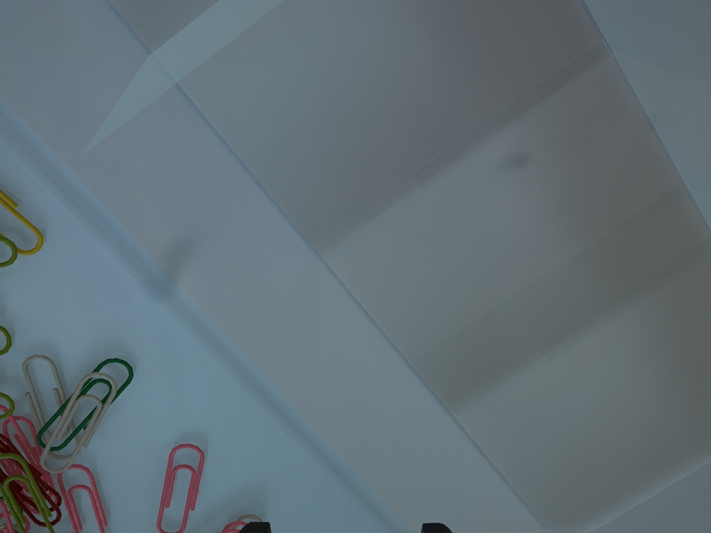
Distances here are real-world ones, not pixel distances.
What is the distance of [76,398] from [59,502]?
0.029 metres

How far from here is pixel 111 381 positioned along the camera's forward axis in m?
0.183

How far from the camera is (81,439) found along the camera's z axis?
187mm

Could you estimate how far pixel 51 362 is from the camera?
0.182m

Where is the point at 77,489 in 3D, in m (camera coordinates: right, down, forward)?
(-0.066, 0.053, 0.197)

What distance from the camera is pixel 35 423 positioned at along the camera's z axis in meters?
0.188

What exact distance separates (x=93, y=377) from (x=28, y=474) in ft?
0.086

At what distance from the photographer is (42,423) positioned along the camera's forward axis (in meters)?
0.188

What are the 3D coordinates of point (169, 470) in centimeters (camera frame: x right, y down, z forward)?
(-4.4, 4.8, 19.8)

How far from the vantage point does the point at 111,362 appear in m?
0.183

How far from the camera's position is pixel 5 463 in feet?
0.623

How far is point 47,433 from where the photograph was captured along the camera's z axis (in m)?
0.190

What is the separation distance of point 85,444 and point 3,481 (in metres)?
0.020
